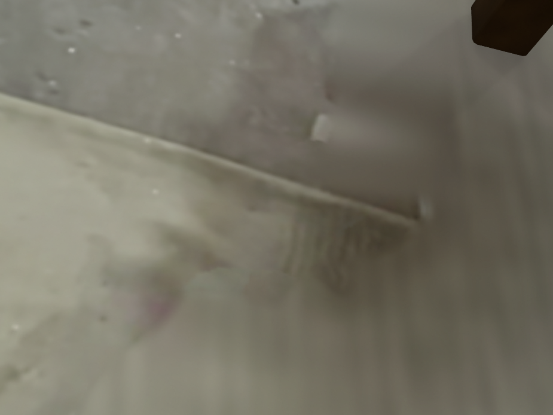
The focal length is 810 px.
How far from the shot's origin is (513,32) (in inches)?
20.60

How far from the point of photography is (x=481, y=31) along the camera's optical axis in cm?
52.7

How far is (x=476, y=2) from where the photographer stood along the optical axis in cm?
54.2

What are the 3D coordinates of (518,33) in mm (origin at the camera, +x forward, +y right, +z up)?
(524, 155, 112)

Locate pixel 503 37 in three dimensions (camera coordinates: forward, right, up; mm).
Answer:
(528, 147, 110)

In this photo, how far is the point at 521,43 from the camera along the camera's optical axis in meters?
0.53

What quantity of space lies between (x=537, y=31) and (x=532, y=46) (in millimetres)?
15

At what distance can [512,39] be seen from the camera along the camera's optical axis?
52.9 cm

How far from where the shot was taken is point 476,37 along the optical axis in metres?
0.53

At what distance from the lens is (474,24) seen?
53.9cm

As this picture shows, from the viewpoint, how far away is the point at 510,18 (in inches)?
20.18

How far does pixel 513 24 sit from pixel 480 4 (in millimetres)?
30

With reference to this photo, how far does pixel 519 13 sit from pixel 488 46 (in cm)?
3.5

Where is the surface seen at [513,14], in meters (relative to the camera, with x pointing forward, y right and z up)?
(0.509, 0.148, 0.121)

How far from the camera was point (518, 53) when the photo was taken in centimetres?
54.0
